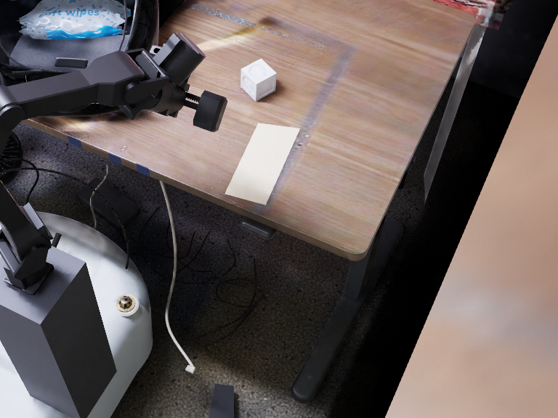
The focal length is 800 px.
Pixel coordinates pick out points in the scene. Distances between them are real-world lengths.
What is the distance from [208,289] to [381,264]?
0.525 meters

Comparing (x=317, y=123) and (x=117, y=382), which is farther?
(x=117, y=382)

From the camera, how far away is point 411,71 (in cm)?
173.8

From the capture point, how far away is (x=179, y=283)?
2382 millimetres

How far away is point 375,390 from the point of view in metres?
2.225

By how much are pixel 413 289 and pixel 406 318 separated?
0.329 ft

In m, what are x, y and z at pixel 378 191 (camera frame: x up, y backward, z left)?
(0.033, -1.549, -0.193)

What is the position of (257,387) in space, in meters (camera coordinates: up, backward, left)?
(-0.493, -2.211, 0.059)

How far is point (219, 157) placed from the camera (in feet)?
5.170

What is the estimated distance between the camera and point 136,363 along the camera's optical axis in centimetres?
209.7

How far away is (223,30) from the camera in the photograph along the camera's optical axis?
1781 millimetres

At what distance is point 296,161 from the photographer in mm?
1581

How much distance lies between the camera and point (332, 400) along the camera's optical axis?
2201mm

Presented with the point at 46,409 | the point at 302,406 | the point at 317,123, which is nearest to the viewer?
the point at 317,123

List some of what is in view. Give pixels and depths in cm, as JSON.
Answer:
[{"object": "small white block", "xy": [261, 85], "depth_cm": 163.9}]

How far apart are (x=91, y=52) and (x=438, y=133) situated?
1224 mm

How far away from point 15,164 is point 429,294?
1347mm

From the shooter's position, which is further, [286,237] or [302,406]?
[286,237]
